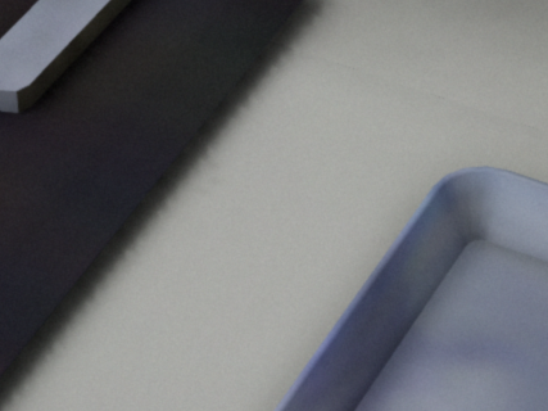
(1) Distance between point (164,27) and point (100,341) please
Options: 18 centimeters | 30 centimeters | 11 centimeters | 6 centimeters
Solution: 11 centimeters
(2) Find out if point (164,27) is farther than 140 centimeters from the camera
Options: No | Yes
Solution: No
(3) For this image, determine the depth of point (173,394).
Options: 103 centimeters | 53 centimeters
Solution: 53 centimeters
